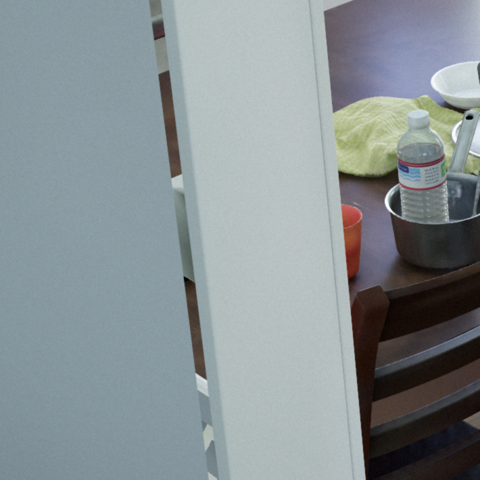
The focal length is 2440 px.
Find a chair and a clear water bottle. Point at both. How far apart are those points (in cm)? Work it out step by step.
Chair: at (455, 447), depth: about 314.6 cm
Clear water bottle: at (416, 153), depth: about 327.7 cm
Difference in the image plane: about 38.3 cm
Depth difference = 327.7 - 314.6 = 13.1 cm
Straight-line distance = sqrt(difference in the image plane^2 + depth difference^2) = sqrt(38.3^2 + 13.1^2) = 40.5 cm
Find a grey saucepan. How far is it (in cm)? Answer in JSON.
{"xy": [431, 240], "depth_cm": 327.7}
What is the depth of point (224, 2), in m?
2.251
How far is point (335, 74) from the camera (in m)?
3.930
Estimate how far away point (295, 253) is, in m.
2.401
